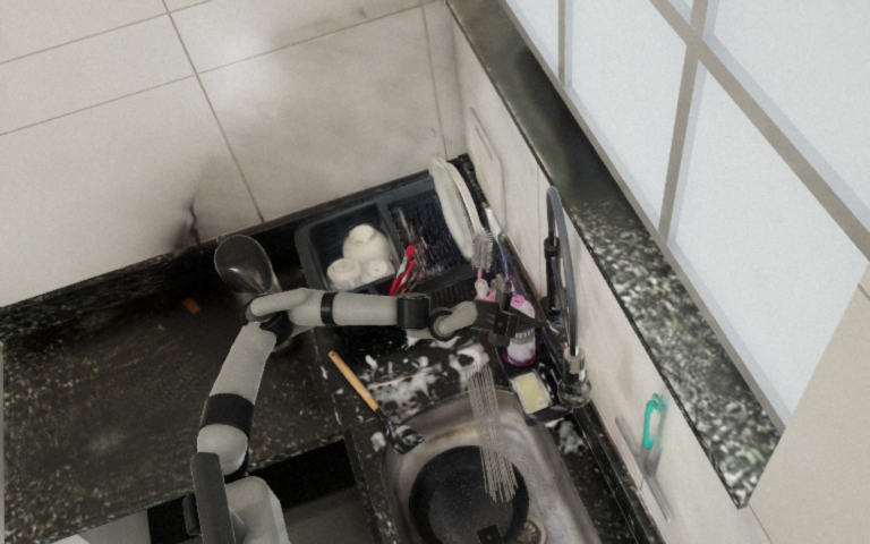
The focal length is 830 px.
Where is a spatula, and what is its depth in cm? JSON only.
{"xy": [406, 438], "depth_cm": 185.2}
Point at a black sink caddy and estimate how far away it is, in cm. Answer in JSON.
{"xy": [547, 380], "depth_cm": 191.3}
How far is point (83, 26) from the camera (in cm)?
162.2
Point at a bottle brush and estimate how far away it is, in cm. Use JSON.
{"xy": [482, 248], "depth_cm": 187.5}
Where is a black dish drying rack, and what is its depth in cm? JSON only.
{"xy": [316, 239], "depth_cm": 217.7}
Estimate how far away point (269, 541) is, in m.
1.370
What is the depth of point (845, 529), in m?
0.860
